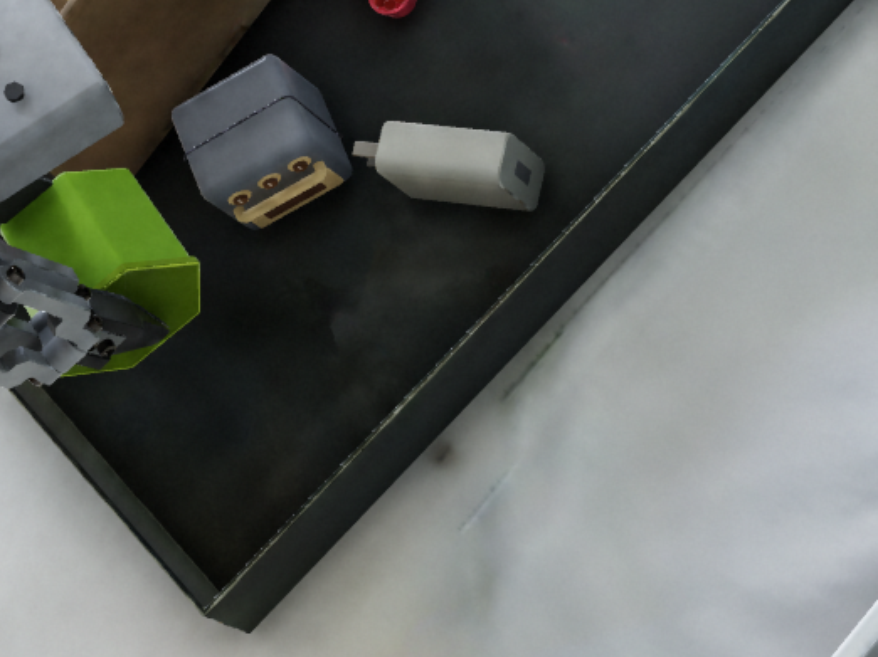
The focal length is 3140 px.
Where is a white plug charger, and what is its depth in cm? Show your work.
Pixel: (401, 162)
Opposite edges: (353, 153), (543, 174)
Size in pixels = √((543 - 353)² + (174 - 153)²) = 191 px
Physical size ≈ 6.3 cm
Depth = focal length · physical size / size in pixels = 3140 · 6.3 / 191 = 103.6 cm
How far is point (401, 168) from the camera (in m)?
1.024
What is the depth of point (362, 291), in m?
1.057
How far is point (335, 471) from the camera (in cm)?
100.7
